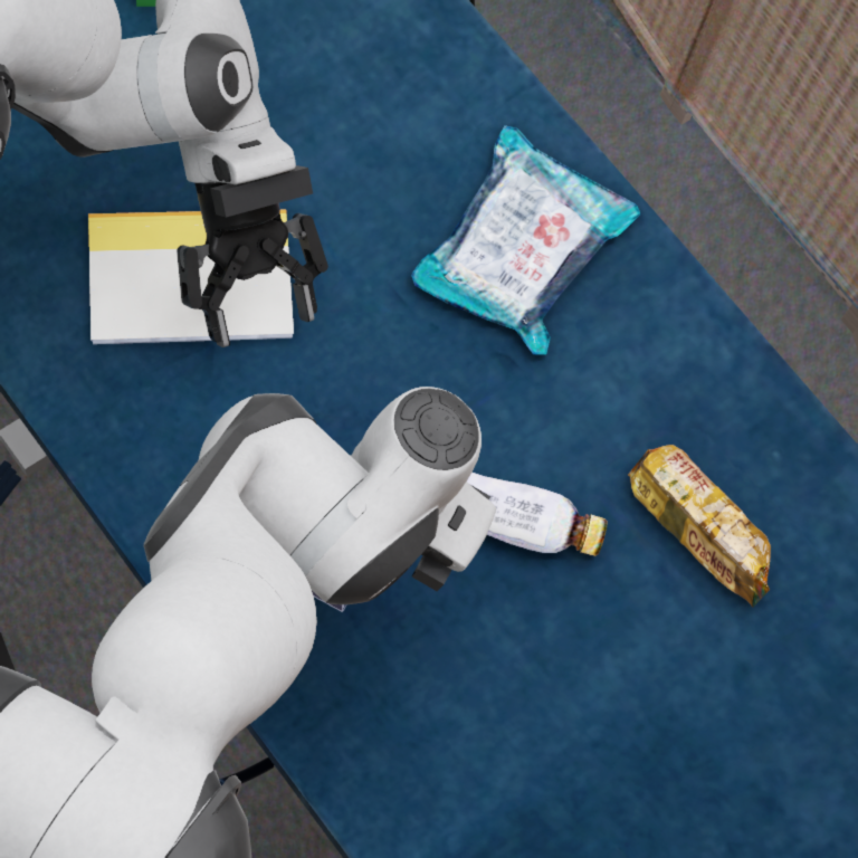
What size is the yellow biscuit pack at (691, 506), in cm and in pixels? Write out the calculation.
True size ≈ 18.2 cm
Edge pixels: (642, 456), (768, 586)
Size in pixels = √((768 - 642)² + (586 - 456)²) = 181 px
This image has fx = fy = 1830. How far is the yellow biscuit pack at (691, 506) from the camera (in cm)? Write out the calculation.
Distance from the camera = focal length · true size / size in pixels = 1830 · 18.2 / 181 = 184.0 cm
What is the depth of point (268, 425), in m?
1.38
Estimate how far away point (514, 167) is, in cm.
201.0
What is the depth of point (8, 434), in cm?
259.7
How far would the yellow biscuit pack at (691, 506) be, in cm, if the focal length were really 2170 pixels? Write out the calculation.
Distance from the camera = focal length · true size / size in pixels = 2170 · 18.2 / 181 = 218.2 cm
